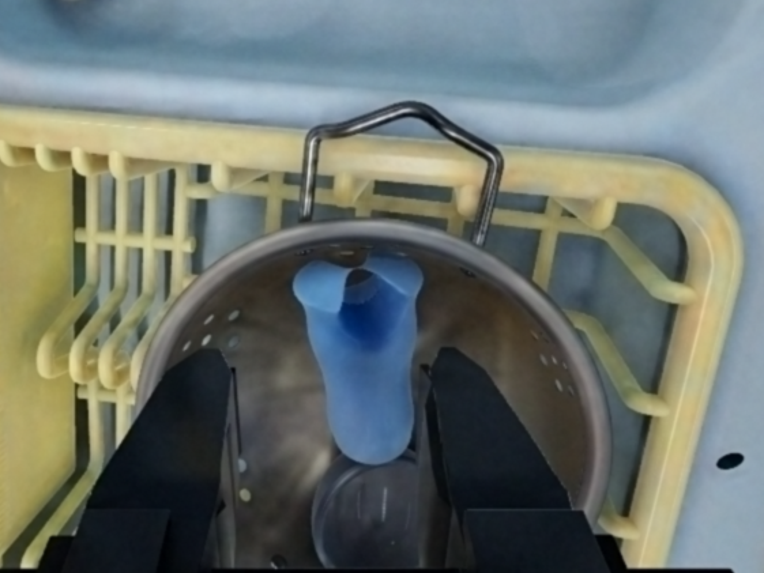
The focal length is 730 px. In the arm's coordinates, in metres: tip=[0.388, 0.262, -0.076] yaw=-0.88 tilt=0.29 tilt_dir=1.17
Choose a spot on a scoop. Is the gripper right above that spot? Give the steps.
Scoop: at (376, 374)
Spot straight below the gripper: (336, 370)
Offset right in the picture ≈ 0.008 m
Offset up in the picture ≈ 0.000 m
Picture right, in the arm's axes = (cos(yaw), sin(yaw)) = (cos(-0.88), sin(-0.88)) = (0.637, -0.771)
Picture up, in the arm's axes = (-sin(yaw), cos(yaw)) = (0.771, 0.637)
Move = offset right × picture right + offset up × picture up = 0.008 × (0.637, -0.771) + 0.000 × (0.771, 0.637) = (0.005, -0.006) m
Target = tip + move = (0.388, 0.262) + (0.005, -0.006) = (0.393, 0.256) m
Length of the move = √(0.005² + (-0.006)²) = 0.008 m
Lined up (within 0.02 m)? 0.008 < 0.02, so yes
